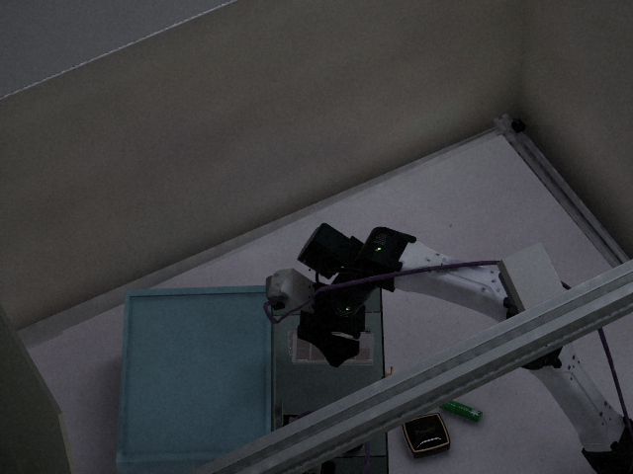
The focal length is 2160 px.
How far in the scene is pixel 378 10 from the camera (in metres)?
3.50

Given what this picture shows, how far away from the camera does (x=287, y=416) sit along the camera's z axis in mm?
3334

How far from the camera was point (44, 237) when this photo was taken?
11.353ft

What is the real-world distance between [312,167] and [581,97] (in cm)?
47.3

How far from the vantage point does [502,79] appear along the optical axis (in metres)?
3.80

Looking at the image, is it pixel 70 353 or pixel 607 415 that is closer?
pixel 607 415

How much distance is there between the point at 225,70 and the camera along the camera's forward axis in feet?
11.17

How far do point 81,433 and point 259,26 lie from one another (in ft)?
2.34

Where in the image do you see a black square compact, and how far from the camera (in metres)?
[428, 439], 3.401 metres

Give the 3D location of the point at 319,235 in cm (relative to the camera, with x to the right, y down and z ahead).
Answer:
(0.5, -0.2, 314.8)

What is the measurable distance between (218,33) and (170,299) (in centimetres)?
43.3

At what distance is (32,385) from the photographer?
203.2 cm

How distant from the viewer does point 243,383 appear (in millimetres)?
3316

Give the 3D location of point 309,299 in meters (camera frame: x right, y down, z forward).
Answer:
(-0.011, 0.090, 3.084)

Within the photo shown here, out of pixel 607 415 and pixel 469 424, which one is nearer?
pixel 607 415

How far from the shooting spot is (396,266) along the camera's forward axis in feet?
10.12

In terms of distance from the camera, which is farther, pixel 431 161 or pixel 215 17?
pixel 431 161

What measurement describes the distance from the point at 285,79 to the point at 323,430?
132.1 centimetres

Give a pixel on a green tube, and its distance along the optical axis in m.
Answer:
(464,413), 3.439 m
